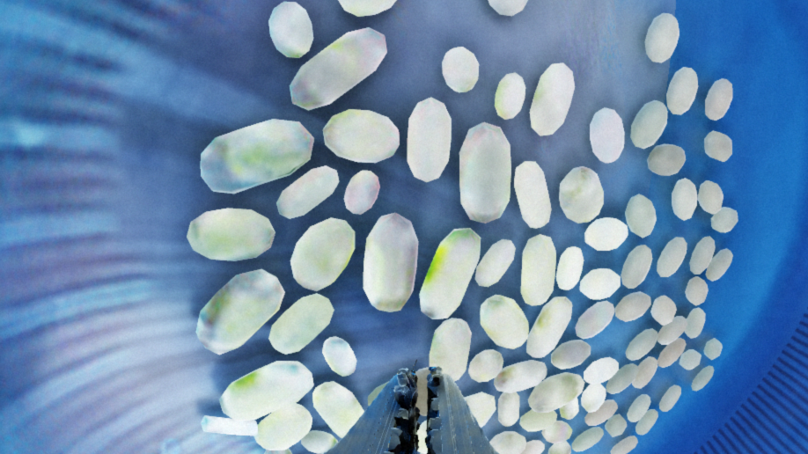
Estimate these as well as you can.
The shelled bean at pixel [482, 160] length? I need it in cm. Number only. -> 2.1
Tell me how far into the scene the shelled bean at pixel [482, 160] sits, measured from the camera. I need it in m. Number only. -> 0.086
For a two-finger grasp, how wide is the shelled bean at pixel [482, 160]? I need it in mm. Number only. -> 10
